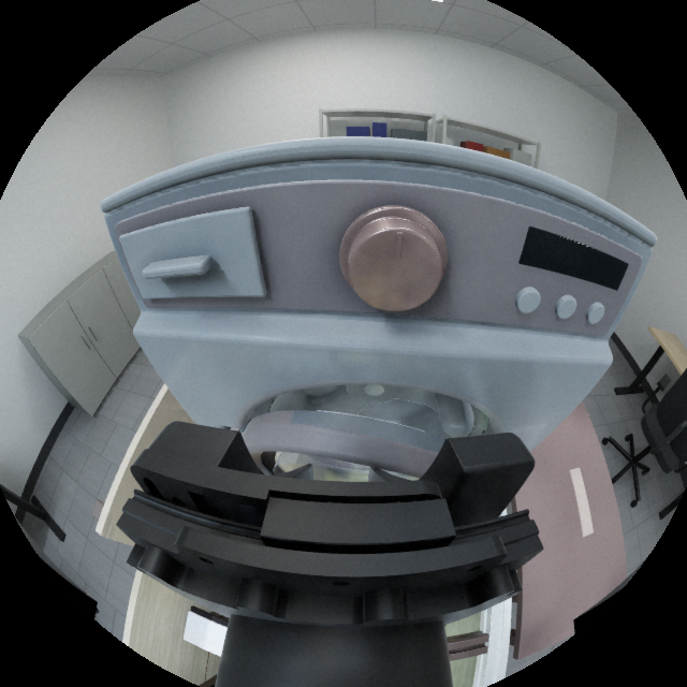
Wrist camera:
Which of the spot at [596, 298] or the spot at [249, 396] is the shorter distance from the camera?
the spot at [596, 298]
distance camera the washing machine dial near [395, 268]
3.8in
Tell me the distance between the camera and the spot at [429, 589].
1.1in
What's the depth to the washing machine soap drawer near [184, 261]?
4.4in
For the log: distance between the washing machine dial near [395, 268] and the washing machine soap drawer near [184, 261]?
4.2in
